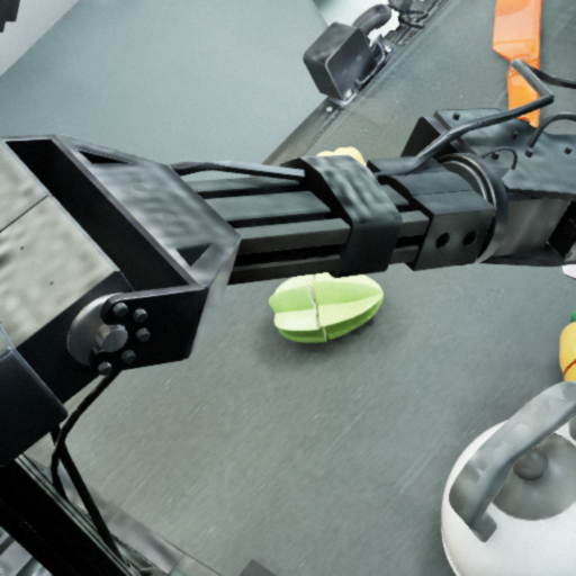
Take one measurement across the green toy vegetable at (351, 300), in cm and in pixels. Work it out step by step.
Real size ≈ 4.6 cm
Edge pixels: (318, 307), (383, 295)
Size in pixels = √((383 - 318)² + (307 - 295)²) = 66 px
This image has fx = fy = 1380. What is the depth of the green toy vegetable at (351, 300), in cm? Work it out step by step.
Distance from the camera = focal length × real size / size in pixels = 1380 × 4.6 / 66 = 96.2 cm
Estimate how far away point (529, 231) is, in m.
0.588
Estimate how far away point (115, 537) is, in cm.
90.0
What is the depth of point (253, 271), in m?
0.489
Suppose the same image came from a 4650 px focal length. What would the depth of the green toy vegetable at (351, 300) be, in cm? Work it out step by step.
Distance from the camera = focal length × real size / size in pixels = 4650 × 4.6 / 66 = 324.1 cm
